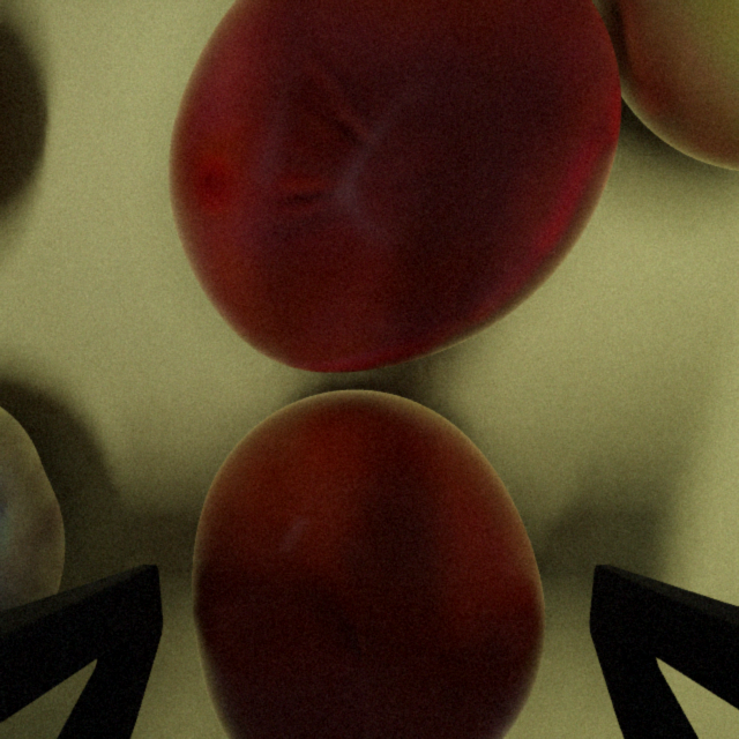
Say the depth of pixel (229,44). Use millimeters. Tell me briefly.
Around 84 millimetres.
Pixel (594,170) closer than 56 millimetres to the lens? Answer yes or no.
no
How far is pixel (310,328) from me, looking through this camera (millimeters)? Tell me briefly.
Estimated at 90 millimetres.
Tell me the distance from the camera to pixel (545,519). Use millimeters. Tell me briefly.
155 millimetres or so.
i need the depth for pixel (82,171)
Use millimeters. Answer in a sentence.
It's roughly 136 millimetres from the lens.
